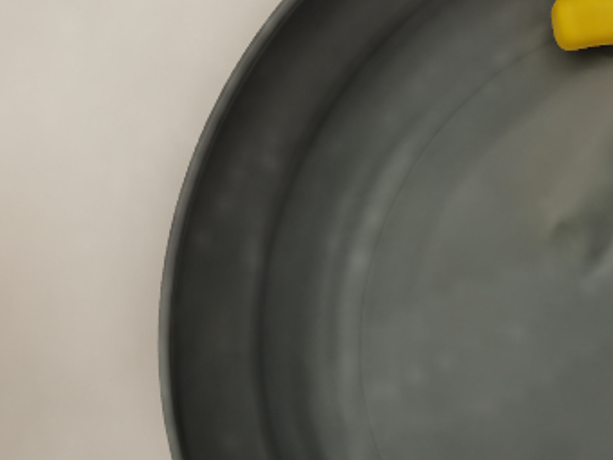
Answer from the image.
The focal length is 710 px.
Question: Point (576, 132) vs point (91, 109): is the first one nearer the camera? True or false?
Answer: True.

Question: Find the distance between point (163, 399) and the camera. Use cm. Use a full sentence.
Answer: Seen from the camera, point (163, 399) lies at a depth of 14.7 cm.

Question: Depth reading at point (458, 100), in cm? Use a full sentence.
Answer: The distance between the lens and point (458, 100) is 16.2 cm.

